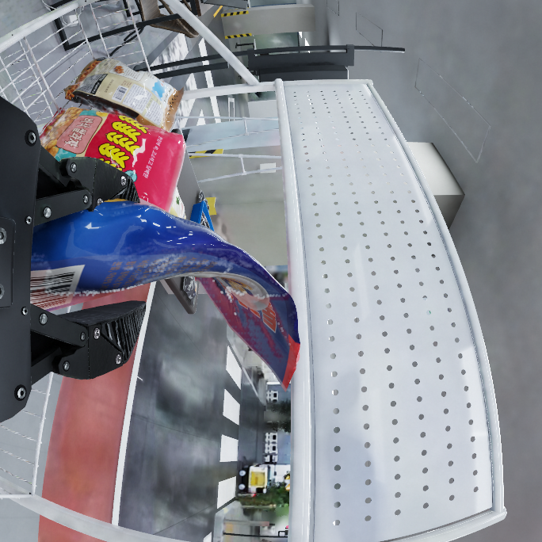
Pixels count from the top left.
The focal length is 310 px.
Am I to the right of the white wire rack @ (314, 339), meaning I should slide left?

No

How far forward is the white wire rack, measured from the fingertips along where the gripper points? [mm] Just the number.

88

vertical offset, wrist-cam image, gripper line to the white wire rack
[mm] Just the number. Use signs: + is up.

-60

